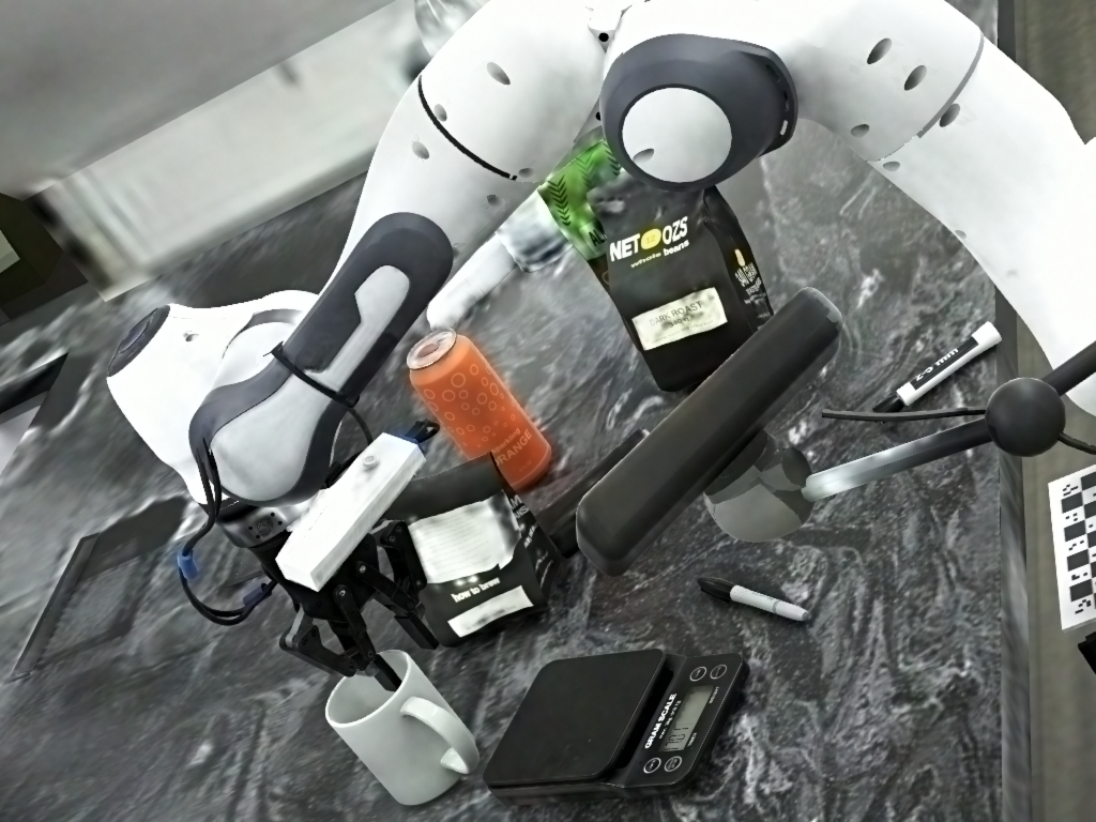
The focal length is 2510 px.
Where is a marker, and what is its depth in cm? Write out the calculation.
Position in the image: (911, 393)
Opposite edges: (902, 401), (996, 329)
Size in pixels = sqrt((996 - 902)^2 + (401 - 329)^2) = 118 px
True size: about 9.4 cm
Distance from the camera = focal length * true size / size in pixels = 2510 * 9.4 / 118 = 199.9 cm
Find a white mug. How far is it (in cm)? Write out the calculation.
Position in the image: (398, 737)
Opposite edges: (362, 760), (442, 696)
Size in pixels = sqrt((442 - 362)^2 + (760 - 696)^2) = 102 px
True size: about 8.0 cm
Distance from the camera = focal length * true size / size in pixels = 2510 * 8.0 / 102 = 196.9 cm
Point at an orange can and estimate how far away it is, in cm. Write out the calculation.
Position in the image: (523, 455)
Opposite edges: (422, 338), (534, 483)
Size in pixels = sqrt((534 - 422)^2 + (483 - 338)^2) = 183 px
True size: about 16.5 cm
Distance from the camera = focal length * true size / size in pixels = 2510 * 16.5 / 183 = 226.3 cm
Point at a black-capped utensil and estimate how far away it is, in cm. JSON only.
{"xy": [716, 590], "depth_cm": 195.0}
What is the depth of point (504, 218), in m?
1.686
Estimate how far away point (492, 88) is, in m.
1.614
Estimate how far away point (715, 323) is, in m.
2.180
